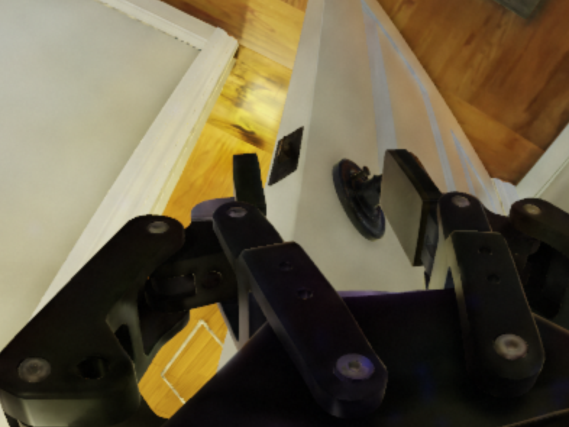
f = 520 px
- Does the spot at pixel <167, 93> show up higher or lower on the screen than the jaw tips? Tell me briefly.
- In the image, the spot at pixel <167, 93> appears higher than the jaw tips.
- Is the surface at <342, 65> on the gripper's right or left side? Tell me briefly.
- Right, as far as I can tell.
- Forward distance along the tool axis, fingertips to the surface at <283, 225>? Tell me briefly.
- Still 0.099 m.
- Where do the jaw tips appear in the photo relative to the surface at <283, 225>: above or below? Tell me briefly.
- In the photo, the jaw tips are above the surface at <283, 225>.
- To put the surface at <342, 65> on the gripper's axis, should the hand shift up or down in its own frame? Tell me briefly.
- It's down in the gripper's frame.
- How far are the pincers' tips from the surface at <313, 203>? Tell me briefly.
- 0.147 m.
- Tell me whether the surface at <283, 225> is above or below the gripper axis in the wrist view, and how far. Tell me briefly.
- A correction of 0.075 m down.
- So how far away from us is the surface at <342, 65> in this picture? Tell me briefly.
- It's about 0.537 m away.
